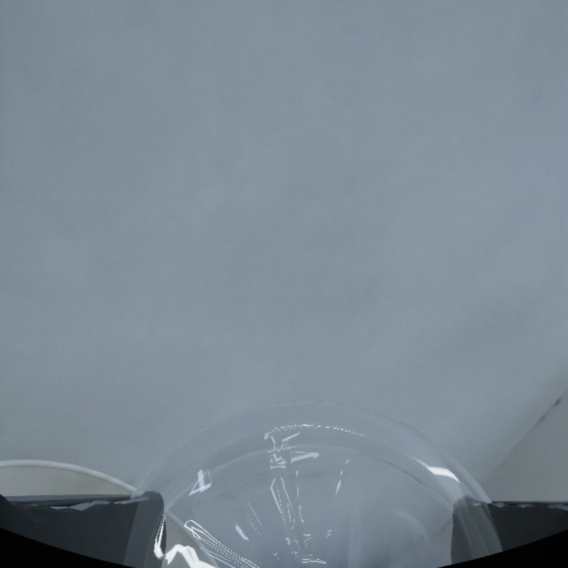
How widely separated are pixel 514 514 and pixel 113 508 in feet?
0.17

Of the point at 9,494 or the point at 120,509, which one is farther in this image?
the point at 9,494

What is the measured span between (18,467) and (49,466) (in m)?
0.02

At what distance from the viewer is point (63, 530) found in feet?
0.23

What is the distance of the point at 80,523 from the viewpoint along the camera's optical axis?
7.4 centimetres

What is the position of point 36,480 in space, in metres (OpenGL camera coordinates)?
(-0.132, -0.105, -0.350)

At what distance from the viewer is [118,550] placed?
8.9 centimetres

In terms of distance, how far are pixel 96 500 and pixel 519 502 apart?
58 millimetres

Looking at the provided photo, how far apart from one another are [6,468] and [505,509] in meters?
0.30

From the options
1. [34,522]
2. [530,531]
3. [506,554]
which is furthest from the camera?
[530,531]

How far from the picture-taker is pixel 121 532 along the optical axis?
0.296 feet

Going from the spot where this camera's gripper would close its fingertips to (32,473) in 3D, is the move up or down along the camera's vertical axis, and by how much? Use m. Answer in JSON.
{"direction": "down", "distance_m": 0.064}

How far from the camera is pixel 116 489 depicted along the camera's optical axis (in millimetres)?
365

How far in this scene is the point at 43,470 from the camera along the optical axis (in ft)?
1.14

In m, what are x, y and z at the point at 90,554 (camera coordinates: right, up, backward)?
(-0.023, -0.032, -0.077)

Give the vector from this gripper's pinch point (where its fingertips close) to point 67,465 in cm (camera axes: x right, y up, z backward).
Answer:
(-12.0, -6.2, -23.7)

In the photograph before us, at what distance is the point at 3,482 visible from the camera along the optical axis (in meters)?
0.34

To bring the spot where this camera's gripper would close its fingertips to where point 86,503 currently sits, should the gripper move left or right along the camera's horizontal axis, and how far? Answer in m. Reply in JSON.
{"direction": "left", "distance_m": 0.028}

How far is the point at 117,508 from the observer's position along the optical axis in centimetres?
8.8

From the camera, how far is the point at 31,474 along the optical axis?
1.135ft

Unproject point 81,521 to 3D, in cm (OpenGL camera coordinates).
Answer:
(-2.3, -2.7, -7.4)

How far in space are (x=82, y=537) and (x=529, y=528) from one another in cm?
5.5

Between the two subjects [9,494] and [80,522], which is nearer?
[80,522]

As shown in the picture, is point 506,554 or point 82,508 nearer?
point 506,554

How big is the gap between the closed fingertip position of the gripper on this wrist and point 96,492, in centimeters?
28.3

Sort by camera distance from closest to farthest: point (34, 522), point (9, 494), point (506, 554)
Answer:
point (506, 554), point (34, 522), point (9, 494)
